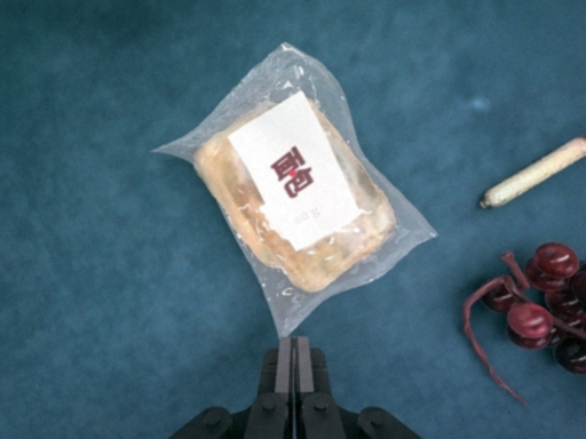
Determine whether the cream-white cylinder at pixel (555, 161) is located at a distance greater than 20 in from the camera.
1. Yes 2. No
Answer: 2
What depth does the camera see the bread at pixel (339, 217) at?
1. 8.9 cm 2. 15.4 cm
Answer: 2
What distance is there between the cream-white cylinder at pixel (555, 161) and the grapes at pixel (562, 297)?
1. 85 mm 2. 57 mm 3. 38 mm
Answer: 1
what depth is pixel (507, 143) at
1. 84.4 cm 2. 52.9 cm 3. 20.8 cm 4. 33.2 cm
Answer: 3
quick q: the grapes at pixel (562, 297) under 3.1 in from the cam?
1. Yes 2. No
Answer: 2
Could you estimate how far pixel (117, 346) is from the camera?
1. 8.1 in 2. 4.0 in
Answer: 1
